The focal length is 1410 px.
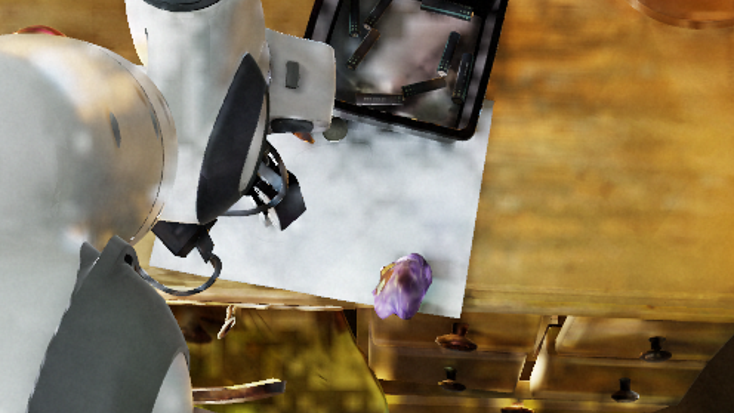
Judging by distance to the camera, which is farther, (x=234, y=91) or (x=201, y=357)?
(x=201, y=357)

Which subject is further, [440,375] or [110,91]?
[440,375]

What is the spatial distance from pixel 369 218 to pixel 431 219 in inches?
2.21

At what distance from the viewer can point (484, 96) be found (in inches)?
49.76

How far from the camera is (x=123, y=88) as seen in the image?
608 mm

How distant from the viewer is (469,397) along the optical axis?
1589mm

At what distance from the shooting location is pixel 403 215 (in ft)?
4.185

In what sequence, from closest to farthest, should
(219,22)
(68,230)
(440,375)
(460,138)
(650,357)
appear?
(68,230)
(219,22)
(460,138)
(650,357)
(440,375)

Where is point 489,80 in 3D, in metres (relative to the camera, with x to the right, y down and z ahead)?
(0.110, -0.113, 1.270)

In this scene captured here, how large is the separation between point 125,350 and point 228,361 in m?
1.068

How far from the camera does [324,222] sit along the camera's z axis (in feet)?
4.183

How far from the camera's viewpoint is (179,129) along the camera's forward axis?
85.4 centimetres

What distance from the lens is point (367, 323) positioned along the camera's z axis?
1.469m

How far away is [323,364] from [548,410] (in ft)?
1.194

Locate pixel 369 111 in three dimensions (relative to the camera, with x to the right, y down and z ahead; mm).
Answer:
(2, -84, 1256)

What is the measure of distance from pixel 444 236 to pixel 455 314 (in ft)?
0.243

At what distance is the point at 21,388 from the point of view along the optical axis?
47.5 centimetres
